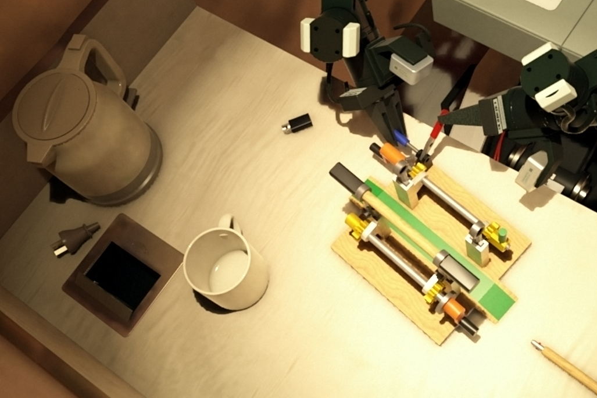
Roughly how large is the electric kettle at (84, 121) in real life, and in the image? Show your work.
Actual span ≈ 20.1 cm
Opposite edges: (36, 76), (145, 179)
Span in the image = √((145 - 36)² + (179 - 76)²) = 150 px
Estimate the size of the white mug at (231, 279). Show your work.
Actual span ≈ 11.9 cm
Opposite edges: (200, 233), (249, 305)
Span in the image = √((249 - 200)² + (305 - 233)²) = 87 px
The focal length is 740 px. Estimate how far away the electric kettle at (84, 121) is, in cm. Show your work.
Distance = focal length · actual span / span in the image = 740 · 20.1 / 150 = 99.2 cm
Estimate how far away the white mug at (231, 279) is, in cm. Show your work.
Distance = focal length · actual span / span in the image = 740 · 11.9 / 87 = 101.2 cm
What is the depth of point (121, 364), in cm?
100.5
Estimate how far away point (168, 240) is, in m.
1.066
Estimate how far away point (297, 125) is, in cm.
108.8
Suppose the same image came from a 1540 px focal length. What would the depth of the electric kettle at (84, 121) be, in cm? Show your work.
Distance = focal length · actual span / span in the image = 1540 · 20.1 / 150 = 206.4 cm
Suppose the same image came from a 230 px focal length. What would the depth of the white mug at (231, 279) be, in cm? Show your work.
Distance = focal length · actual span / span in the image = 230 · 11.9 / 87 = 31.5 cm
